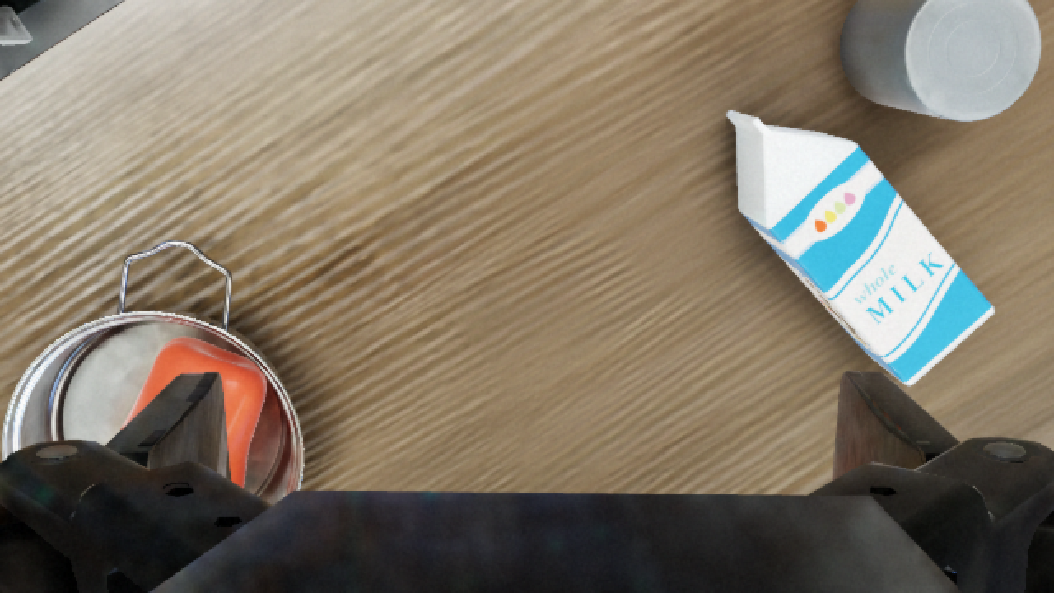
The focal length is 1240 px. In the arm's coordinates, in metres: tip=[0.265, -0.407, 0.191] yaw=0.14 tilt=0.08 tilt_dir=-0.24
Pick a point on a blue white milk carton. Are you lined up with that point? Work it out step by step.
Blue white milk carton: pixel (896, 257)
Spot straight below the gripper: (475, 180)
Error right in the picture ≈ 0.137 m
Error up in the picture ≈ -0.022 m
Picture right, in the arm's axes = (cos(yaw), sin(yaw)) = (cos(0.14), sin(0.14)) = (0.990, 0.140)
Picture up, in the arm's axes = (-sin(yaw), cos(yaw)) = (-0.140, 0.990)
Move = error right × picture right + error up × picture up = 0.137 × (0.990, 0.140) + (-0.022) × (-0.140, 0.990) = (0.139, -0.003) m
Target = tip + move = (0.265, -0.407) + (0.139, -0.003) = (0.404, -0.410) m
Length of the move = √(0.139² + (-0.003)²) = 0.139 m
Lined up (within 0.02 m)? 0.139 ≥ 0.02, so no
